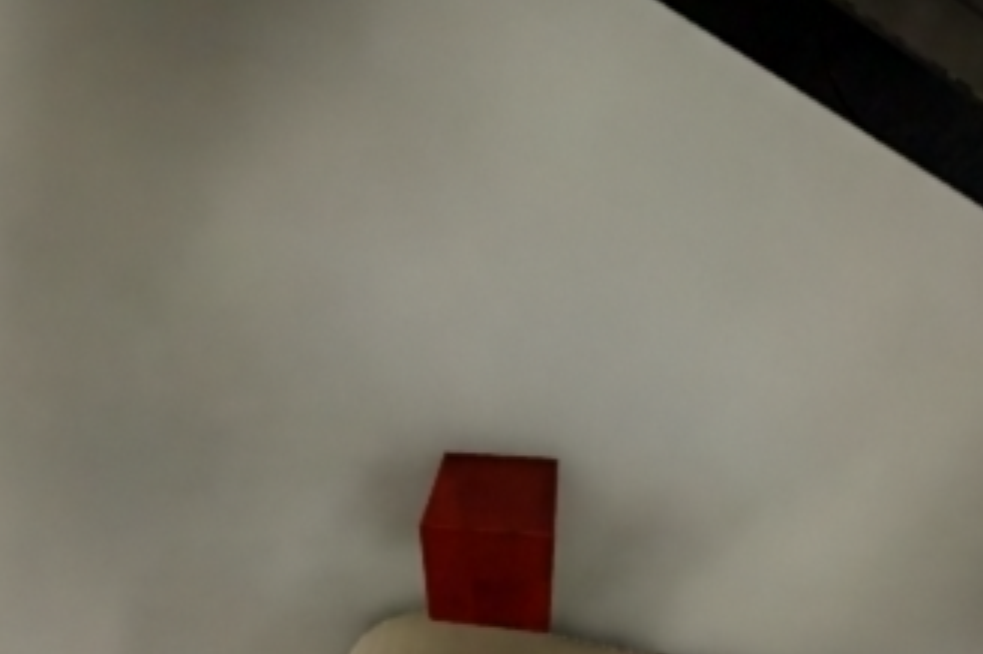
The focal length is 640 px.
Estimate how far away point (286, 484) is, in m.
0.288
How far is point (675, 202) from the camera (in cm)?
21.9
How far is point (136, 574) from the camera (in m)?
0.321
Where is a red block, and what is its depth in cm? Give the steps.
Pixel: (484, 580)
Opposite edges: (482, 626), (492, 453)
Span in the image = √((492 − 482)² + (626 − 453)²) = 173 px
Real span ≈ 6.9 cm
Depth = focal length × real span / span in the image = 640 × 6.9 / 173 = 25.5 cm
